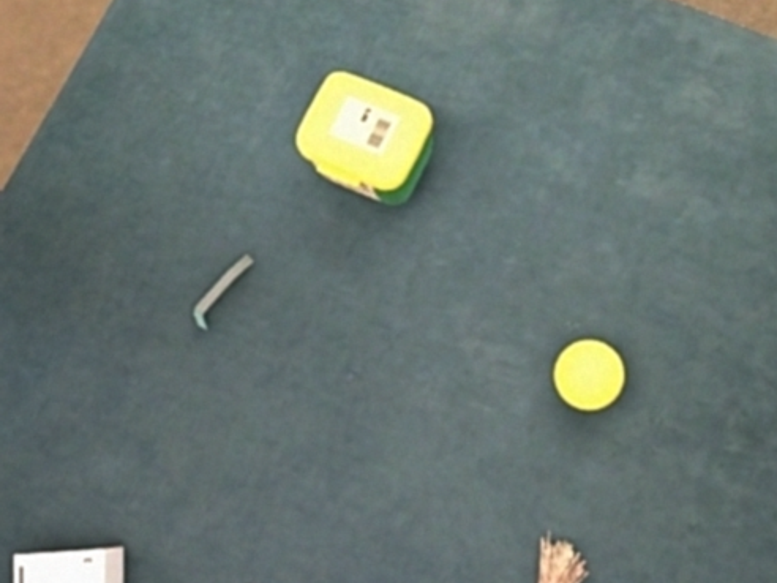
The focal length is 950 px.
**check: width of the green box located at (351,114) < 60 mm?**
No.

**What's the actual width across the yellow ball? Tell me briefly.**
roughly 50 mm

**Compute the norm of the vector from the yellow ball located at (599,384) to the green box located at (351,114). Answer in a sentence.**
I get 272 mm.

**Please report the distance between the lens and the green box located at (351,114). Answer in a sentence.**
That's 712 mm.

